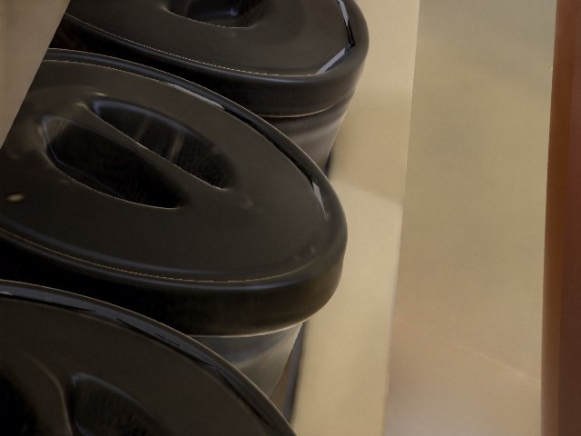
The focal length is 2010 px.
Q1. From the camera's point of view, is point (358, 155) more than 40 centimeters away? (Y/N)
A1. Y

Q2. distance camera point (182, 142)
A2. around 49.8 centimeters

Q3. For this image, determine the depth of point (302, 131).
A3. around 56.0 centimeters

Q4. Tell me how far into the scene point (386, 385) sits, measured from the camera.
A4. around 49.6 centimeters

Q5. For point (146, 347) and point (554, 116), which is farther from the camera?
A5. point (554, 116)

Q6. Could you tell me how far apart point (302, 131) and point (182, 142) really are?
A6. around 6.9 centimeters

